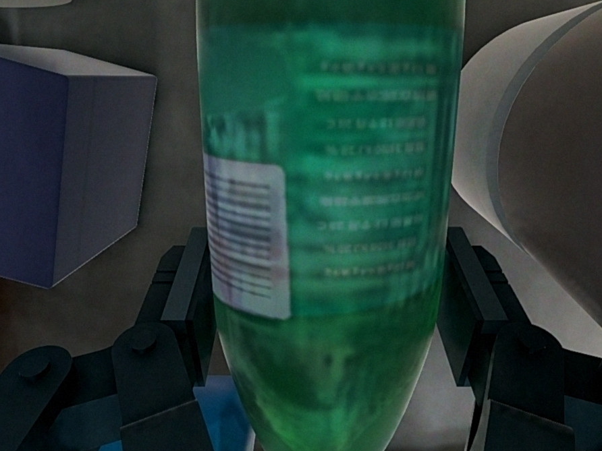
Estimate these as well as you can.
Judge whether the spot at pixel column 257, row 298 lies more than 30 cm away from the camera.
Nope.
